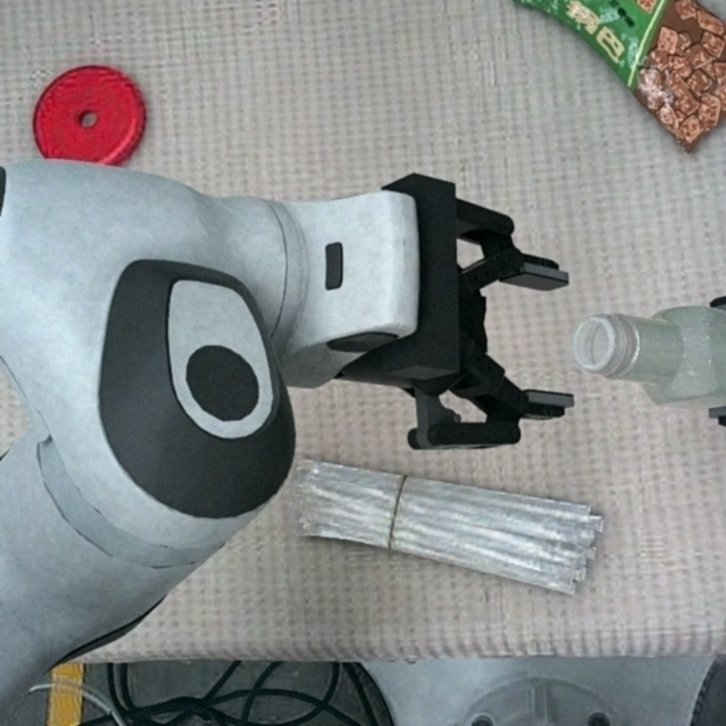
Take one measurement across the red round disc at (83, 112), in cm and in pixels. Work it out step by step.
Real span ≈ 10.0 cm
Opposite edges: (35, 107), (146, 120)
Span in pixels = √((146 - 35)² + (120 - 107)²) = 112 px
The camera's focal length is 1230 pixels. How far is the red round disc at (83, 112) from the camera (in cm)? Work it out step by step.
Distance = focal length × real span / span in pixels = 1230 × 10.0 / 112 = 109.8 cm
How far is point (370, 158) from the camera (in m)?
1.014
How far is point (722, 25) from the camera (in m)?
0.984
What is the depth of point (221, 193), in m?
1.024
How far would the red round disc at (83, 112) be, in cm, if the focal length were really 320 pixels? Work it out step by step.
Distance = focal length × real span / span in pixels = 320 × 10.0 / 112 = 28.6 cm
